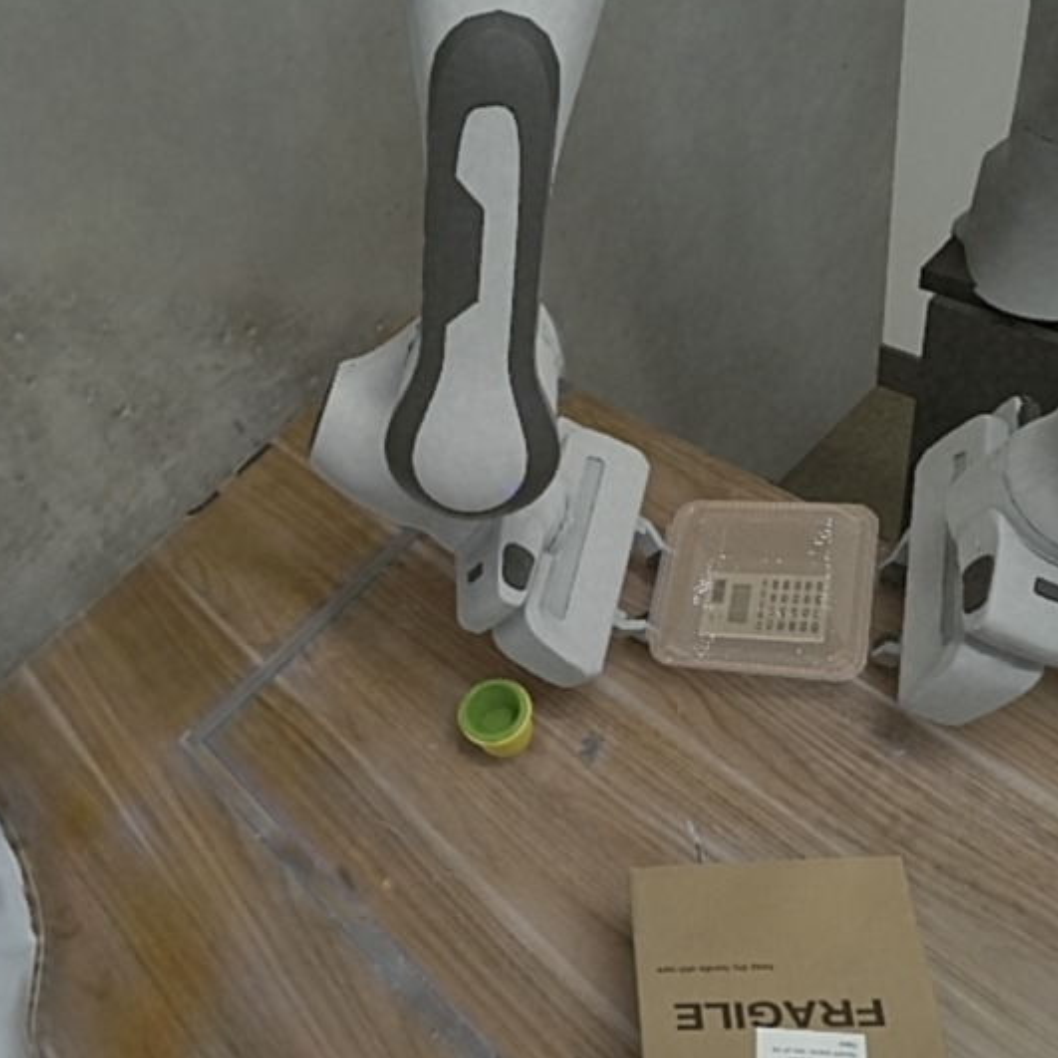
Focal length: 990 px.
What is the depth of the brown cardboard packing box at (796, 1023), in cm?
49.0
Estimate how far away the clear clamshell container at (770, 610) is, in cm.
71.4
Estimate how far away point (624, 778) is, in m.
0.711
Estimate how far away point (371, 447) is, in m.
0.652
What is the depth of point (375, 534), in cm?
91.4
